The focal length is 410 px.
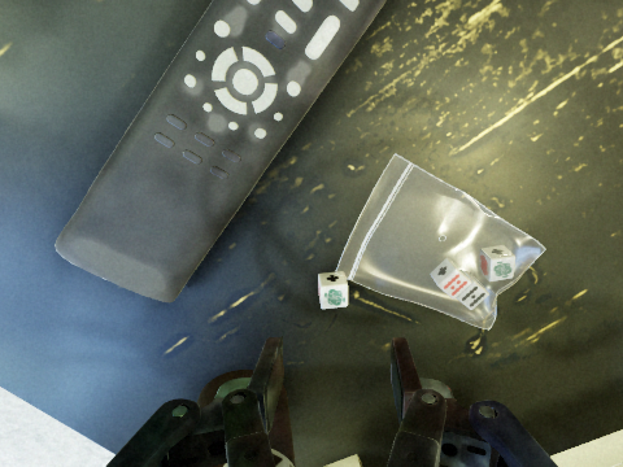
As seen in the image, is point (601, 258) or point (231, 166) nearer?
point (231, 166)

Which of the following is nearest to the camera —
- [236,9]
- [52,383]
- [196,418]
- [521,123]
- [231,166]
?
[196,418]

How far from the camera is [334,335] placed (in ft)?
0.892

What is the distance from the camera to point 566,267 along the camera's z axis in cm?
26.4

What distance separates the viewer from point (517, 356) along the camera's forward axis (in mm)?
295

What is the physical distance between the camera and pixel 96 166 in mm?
214

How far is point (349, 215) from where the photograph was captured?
236mm

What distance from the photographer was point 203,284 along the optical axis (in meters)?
0.248

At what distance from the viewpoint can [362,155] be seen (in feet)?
0.724

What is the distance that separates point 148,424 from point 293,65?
0.143 meters

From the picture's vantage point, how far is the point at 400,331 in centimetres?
27.5

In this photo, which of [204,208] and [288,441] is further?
[288,441]

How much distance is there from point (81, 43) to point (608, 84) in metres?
0.264

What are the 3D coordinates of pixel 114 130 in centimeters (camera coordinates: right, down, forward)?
(-9.4, -5.0, 20.7)

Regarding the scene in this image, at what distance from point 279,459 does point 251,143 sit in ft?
0.549

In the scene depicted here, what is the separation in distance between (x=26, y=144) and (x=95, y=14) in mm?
70

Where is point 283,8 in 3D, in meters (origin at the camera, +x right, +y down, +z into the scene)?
(-0.011, -0.088, 0.163)
